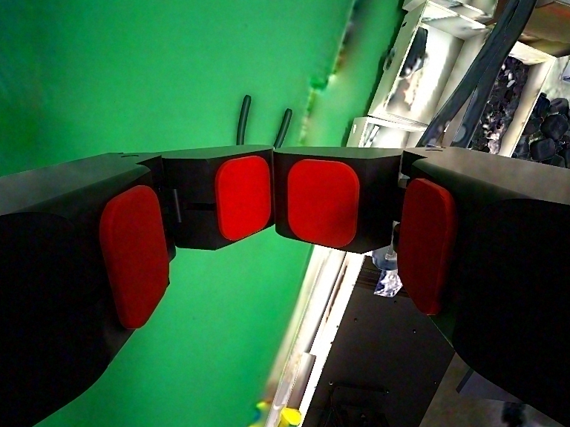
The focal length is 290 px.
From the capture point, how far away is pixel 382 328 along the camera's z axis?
83.4cm

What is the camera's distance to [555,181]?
62mm

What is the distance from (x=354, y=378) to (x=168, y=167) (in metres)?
0.945

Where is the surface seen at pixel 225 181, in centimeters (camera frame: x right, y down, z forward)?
(-2.3, -1.3, 11.4)

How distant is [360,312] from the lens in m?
0.811

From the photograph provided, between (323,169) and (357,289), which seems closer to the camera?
(323,169)

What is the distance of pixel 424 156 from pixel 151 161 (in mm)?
92

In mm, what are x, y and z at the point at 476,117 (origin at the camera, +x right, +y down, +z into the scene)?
(204, -102, 312)

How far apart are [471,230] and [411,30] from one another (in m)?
0.312

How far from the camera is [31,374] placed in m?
0.054

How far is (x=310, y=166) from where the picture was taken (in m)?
0.113

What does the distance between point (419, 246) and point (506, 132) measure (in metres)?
0.375

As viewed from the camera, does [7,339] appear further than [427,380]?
No

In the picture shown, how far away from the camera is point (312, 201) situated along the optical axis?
0.383 ft

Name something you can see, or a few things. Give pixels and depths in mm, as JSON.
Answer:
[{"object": "pliers", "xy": [246, 99], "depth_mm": 320}, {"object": "long dark curved strips", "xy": [513, 29], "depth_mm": 267}]

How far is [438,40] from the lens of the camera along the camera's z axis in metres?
0.325

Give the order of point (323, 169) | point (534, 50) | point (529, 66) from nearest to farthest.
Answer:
1. point (323, 169)
2. point (534, 50)
3. point (529, 66)

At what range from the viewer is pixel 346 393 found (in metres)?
0.861
